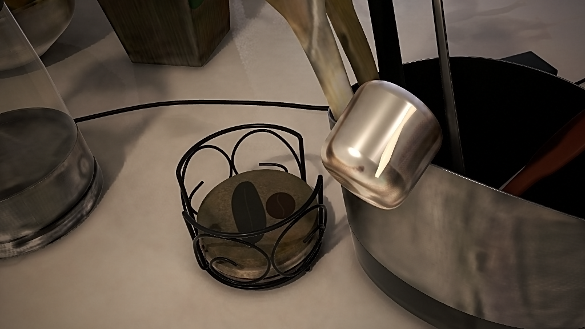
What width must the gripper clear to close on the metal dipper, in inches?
1.9 inches

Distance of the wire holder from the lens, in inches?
16.2 inches

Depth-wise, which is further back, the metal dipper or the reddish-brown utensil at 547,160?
the reddish-brown utensil

